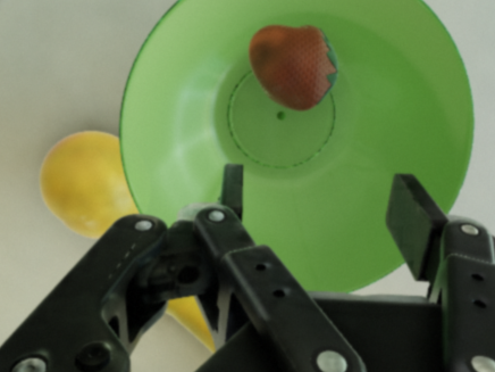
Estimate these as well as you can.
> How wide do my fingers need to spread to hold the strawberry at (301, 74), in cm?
around 4.5 centimetres
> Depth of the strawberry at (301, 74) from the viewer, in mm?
around 232 millimetres
